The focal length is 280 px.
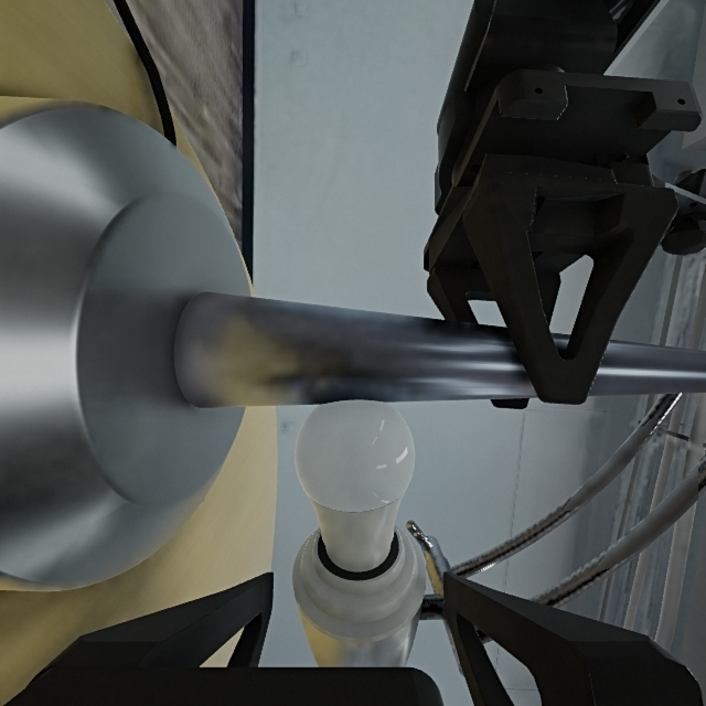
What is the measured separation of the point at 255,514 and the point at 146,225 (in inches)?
11.19

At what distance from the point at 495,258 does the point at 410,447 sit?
7.5 centimetres

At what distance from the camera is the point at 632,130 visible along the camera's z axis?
3.94 inches

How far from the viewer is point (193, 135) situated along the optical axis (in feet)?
4.493

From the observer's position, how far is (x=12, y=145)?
2.14 inches

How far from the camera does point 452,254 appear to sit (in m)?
0.142

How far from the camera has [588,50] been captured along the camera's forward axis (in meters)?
0.120

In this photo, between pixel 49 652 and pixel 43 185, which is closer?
pixel 43 185

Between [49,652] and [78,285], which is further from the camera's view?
[49,652]

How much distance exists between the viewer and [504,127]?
10.2cm

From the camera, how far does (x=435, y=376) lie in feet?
0.334

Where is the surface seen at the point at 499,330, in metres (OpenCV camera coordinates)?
(0.057, -0.009, 0.110)

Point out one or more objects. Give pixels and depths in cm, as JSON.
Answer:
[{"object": "black power cord", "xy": [168, 135], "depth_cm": 11.7}]

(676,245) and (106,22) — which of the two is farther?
(676,245)

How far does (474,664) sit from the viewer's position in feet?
0.299

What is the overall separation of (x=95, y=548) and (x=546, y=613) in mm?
115

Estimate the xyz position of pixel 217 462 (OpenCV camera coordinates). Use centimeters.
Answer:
(-6.3, 5.1, 13.1)

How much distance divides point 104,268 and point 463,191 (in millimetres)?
133
